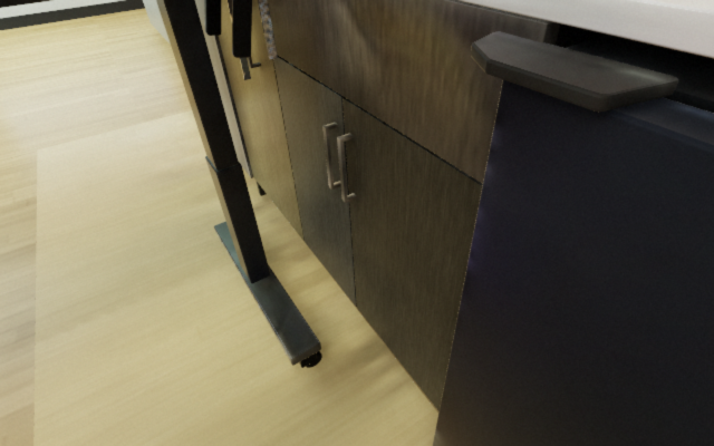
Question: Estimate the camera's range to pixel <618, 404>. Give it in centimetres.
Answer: 34.2 cm

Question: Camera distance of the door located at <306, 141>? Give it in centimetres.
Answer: 88.8 cm

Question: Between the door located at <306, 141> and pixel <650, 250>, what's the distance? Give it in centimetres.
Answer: 72.1 cm

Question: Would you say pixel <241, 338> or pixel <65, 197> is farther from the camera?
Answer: Pixel <65, 197>

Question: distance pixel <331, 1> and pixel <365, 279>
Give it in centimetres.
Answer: 54.7 cm

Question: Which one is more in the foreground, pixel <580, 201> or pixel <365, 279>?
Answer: Pixel <580, 201>

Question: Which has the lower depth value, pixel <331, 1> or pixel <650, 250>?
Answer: Pixel <650, 250>

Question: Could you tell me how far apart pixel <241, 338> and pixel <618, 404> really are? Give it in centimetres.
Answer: 93.1 cm

